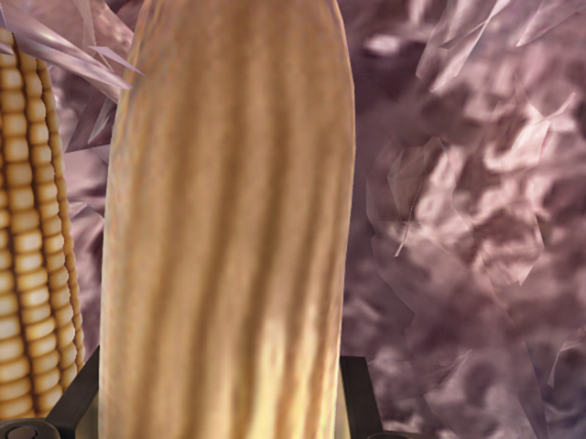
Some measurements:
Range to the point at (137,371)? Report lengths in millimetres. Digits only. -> 119
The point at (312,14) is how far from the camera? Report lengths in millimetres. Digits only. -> 111
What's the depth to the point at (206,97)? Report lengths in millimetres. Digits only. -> 106
